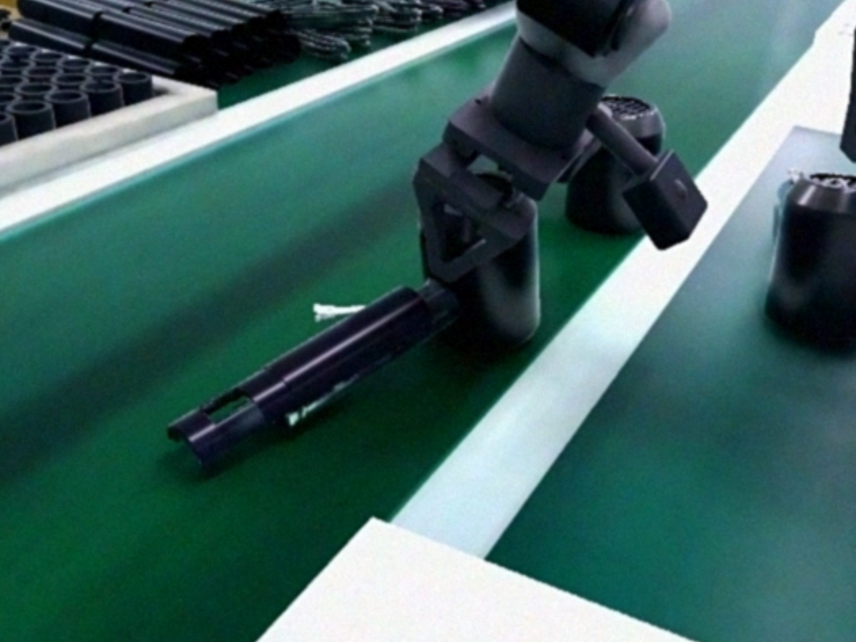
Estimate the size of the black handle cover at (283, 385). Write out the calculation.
Actual size ≈ 15.9 cm
Endpoints: (187, 445), (424, 298)
Size in pixels = √((424 − 187)² + (445 − 298)²) = 279 px
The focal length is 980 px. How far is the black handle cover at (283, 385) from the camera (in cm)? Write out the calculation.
Depth = focal length × actual size / size in pixels = 980 × 15.9 / 279 = 55.8 cm
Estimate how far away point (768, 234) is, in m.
0.820
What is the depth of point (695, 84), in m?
1.222
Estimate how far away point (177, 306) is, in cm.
65.4
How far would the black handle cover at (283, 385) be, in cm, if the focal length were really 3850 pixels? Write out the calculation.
Depth = focal length × actual size / size in pixels = 3850 × 15.9 / 279 = 219.4 cm
